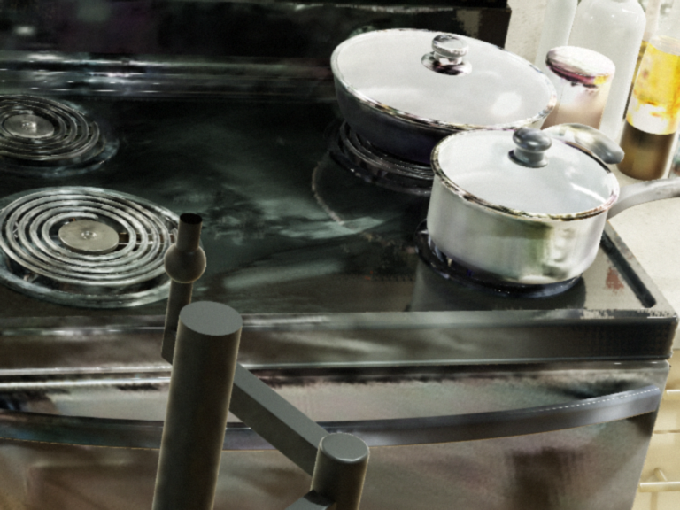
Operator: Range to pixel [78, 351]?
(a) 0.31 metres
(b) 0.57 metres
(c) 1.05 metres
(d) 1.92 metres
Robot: d
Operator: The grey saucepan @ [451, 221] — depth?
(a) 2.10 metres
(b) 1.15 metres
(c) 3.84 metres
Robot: a
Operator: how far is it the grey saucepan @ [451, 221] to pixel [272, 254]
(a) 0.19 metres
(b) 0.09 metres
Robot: a
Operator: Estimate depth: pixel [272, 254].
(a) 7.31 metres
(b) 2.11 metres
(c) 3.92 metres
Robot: b
